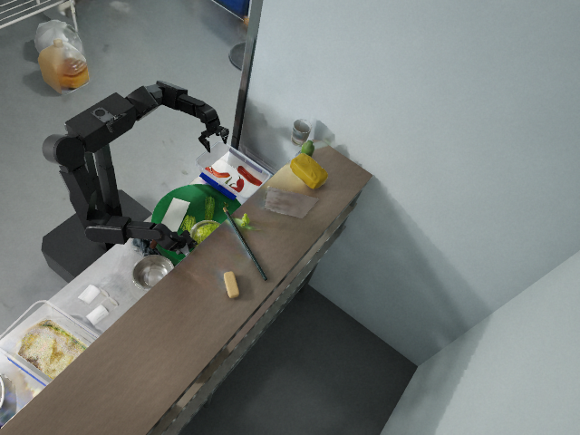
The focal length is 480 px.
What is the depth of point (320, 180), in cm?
205.9
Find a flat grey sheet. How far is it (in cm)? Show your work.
Pixel: (281, 203)
Edges: (266, 197), (310, 209)
Size in the image = √((310 - 266)² + (209 - 197)²) = 46 px
Real size ≈ 19.6 cm
Distance from the camera = focal length · real size / size in the image = 480 · 19.6 / 46 = 204.5 cm
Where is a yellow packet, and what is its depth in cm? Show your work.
Pixel: (304, 166)
Edges: (294, 157), (322, 183)
Size in the image = √((322 - 294)² + (183 - 157)²) = 38 px
Real size ≈ 17.2 cm
Distance from the camera = focal length · real size / size in the image = 480 · 17.2 / 38 = 217.3 cm
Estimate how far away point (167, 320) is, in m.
1.652
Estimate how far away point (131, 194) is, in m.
3.360
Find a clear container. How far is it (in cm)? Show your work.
Pixel: (302, 134)
Edges: (297, 146), (304, 119)
Size in the image = √((304 - 297)² + (146 - 119)²) = 28 px
Real size ≈ 12.7 cm
Distance from the camera = focal length · real size / size in the image = 480 · 12.7 / 28 = 217.7 cm
